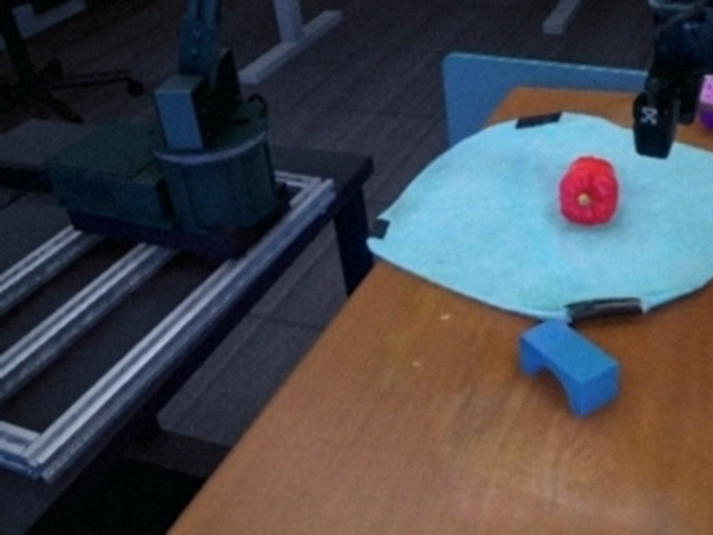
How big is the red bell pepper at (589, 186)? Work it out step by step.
Physical size ≈ 6.0 cm
Edge pixels: (589, 155), (589, 225)
Size in the image = 225 - 155 = 70 px
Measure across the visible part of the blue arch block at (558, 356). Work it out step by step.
Physical size ≈ 6.6 cm
Edge pixels: (528, 331), (610, 399)
Size in the image = sqrt((610 - 528)^2 + (399 - 331)^2) = 107 px
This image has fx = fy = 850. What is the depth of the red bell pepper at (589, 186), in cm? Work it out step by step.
Depth = focal length * physical size / size in the image = 850 * 6.0 / 70 = 72.9 cm
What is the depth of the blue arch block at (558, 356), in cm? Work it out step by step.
Depth = focal length * physical size / size in the image = 850 * 6.6 / 107 = 52.4 cm
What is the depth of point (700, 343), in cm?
56.8
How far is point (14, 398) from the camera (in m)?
0.626
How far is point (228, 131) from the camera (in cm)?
67.8
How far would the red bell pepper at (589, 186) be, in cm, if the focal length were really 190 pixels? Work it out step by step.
Depth = focal length * physical size / size in the image = 190 * 6.0 / 70 = 16.3 cm
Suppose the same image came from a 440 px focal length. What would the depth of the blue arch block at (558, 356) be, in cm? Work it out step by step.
Depth = focal length * physical size / size in the image = 440 * 6.6 / 107 = 27.1 cm
